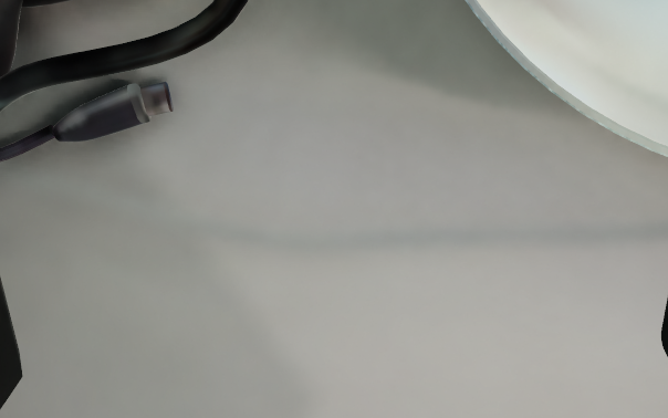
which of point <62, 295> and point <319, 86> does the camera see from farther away point <62, 295>
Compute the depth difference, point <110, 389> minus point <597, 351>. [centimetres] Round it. 5 cm
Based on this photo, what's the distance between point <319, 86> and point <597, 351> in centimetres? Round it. 9 cm
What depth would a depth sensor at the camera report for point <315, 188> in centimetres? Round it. 24 cm
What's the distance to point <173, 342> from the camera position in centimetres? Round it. 26 cm
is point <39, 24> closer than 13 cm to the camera no
